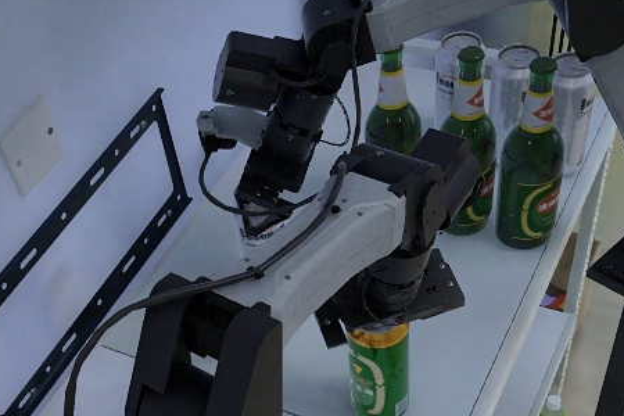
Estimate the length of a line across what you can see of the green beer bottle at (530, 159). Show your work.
Actual span ~ 7.5 cm
Opposite edges: (499, 156), (564, 163)
Span in the image = sqrt((564 - 499)**2 + (163 - 156)**2) = 65 px
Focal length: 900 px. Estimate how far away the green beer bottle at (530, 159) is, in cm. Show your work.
Depth = focal length * actual span / span in the image = 900 * 7.5 / 65 = 103.8 cm
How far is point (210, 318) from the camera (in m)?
0.597
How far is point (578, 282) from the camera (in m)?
1.633
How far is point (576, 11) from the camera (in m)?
0.839
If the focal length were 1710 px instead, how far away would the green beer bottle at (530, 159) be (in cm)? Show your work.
Depth = focal length * actual span / span in the image = 1710 * 7.5 / 65 = 197.3 cm
